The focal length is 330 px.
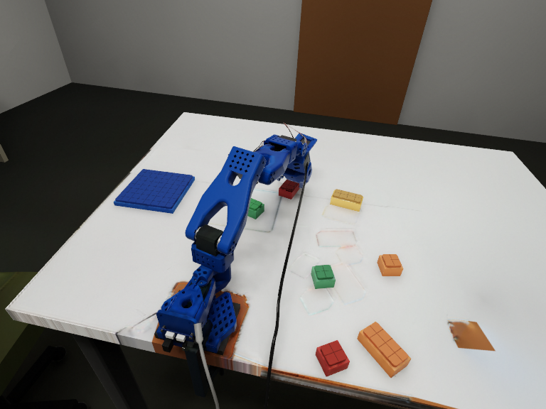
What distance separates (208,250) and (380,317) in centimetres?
27.9

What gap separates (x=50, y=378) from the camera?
3.645 feet

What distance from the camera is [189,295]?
1.396 feet

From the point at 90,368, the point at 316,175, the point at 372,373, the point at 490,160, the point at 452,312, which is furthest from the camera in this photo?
the point at 90,368

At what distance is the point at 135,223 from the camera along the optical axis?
65.0 centimetres

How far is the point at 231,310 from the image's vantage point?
473 mm

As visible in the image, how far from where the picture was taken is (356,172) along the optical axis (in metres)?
0.829

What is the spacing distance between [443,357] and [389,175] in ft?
1.532

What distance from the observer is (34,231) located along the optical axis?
1.663 meters

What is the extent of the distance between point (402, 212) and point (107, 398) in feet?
3.514

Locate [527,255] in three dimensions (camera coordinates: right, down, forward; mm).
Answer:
(474, 95, 619)

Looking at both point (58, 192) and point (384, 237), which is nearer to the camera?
point (384, 237)

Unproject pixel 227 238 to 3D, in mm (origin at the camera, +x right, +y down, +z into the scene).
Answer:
(-58, 43, 423)

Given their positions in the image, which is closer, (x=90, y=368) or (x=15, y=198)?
(x=90, y=368)

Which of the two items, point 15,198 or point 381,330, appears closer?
point 381,330

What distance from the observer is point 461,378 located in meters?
0.435

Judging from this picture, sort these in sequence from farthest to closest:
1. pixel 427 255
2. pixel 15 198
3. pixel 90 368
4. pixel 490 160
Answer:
pixel 15 198 > pixel 90 368 > pixel 490 160 > pixel 427 255

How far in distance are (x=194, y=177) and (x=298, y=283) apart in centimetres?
37.0

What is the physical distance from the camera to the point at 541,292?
0.552 m

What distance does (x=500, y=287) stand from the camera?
0.556m

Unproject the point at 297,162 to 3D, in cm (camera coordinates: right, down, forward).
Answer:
(4.5, -7.6, 61.0)

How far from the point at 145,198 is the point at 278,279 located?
1.099 ft

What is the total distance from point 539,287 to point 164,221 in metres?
0.677
